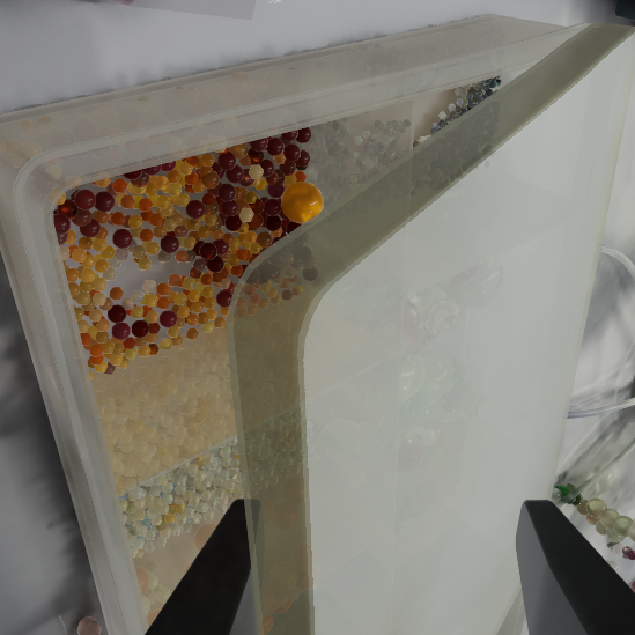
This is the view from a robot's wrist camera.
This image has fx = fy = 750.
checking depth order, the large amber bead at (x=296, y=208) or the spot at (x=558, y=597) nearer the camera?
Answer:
spot at (x=558, y=597)
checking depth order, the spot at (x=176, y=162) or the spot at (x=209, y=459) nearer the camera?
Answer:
spot at (x=176, y=162)
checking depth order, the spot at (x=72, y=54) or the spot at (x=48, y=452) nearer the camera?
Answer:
spot at (x=72, y=54)
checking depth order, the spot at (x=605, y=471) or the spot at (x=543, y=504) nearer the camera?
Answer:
spot at (x=543, y=504)
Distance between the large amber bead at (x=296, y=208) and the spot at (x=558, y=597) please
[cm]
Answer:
9.1
